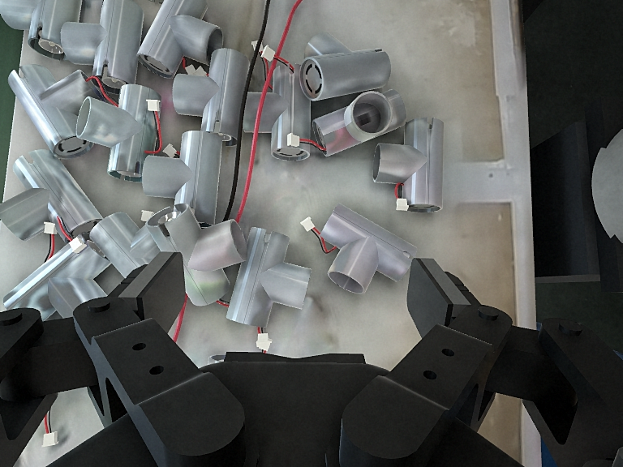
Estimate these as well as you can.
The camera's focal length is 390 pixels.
<question>The grey housing near (163, 45) is on the left or the right of the end effector?</question>
<answer>left</answer>
<question>From the wrist camera view, how far is pixel (450, 118) from the fingertips, in millimeters?</question>
<answer>267 millimetres</answer>
<question>Pixel (14, 242) is on the left or the right of the end effector?</question>
<answer>left</answer>
<question>Measured only along the gripper's pointing direction, how far away from the fingertips is the grey housing near (163, 45), in millimeters?</question>
<answer>215 millimetres</answer>
<question>Looking down the gripper's axis, how far ahead of the tips is pixel (577, 247), in millimeters?</question>
<answer>183 millimetres</answer>
<question>How far into the scene is pixel (14, 242), counting from the camera, in millimeters?</question>
<answer>322 millimetres</answer>
